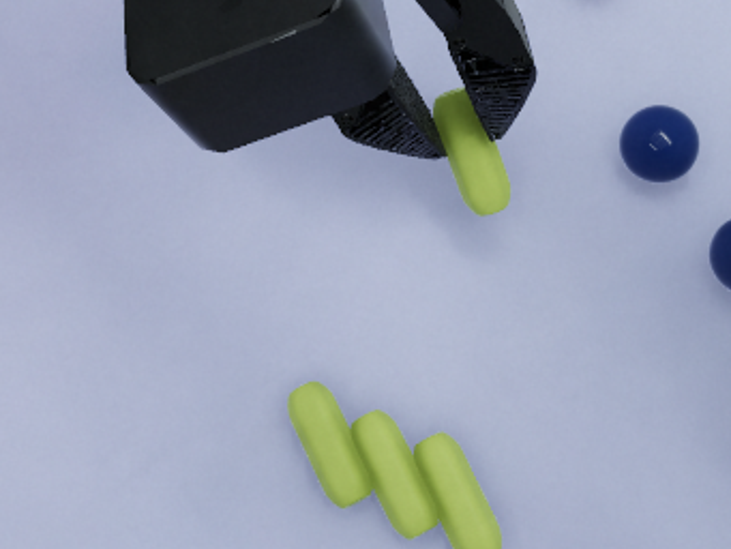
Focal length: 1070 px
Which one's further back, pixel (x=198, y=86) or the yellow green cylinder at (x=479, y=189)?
the yellow green cylinder at (x=479, y=189)

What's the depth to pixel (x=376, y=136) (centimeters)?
about 40.6cm

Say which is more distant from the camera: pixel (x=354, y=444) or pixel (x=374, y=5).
pixel (x=354, y=444)

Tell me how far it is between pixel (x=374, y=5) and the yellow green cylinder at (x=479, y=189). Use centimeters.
about 22.4cm

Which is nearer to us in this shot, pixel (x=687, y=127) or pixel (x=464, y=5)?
pixel (x=464, y=5)

